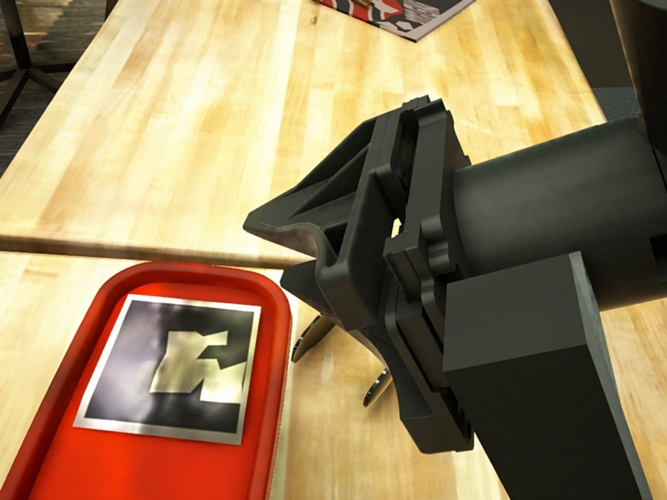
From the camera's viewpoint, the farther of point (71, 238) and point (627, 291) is point (71, 238).
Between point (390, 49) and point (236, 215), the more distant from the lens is point (390, 49).
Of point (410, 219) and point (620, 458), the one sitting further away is point (410, 219).
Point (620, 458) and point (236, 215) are 0.45 m apart.
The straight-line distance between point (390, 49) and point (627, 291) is 0.66 m.
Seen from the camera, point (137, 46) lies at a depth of 0.74 m.
